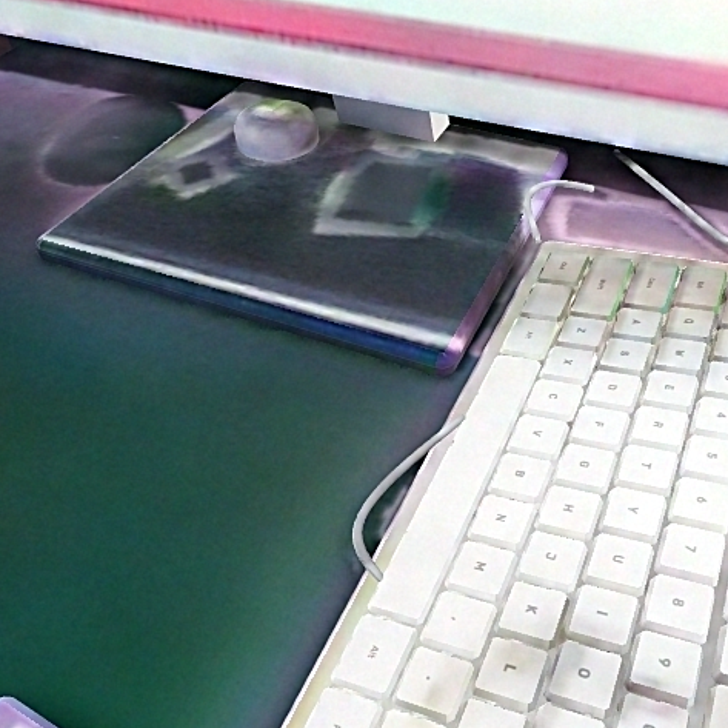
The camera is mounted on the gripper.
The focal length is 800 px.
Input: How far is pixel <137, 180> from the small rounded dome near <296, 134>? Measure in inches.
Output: 3.1
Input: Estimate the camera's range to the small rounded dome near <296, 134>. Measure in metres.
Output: 0.410
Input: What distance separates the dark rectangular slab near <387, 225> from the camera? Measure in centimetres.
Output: 36.9
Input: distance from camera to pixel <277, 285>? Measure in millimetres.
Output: 343
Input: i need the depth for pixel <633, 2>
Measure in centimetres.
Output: 24.5
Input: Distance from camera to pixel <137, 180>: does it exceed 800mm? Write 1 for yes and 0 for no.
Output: 0
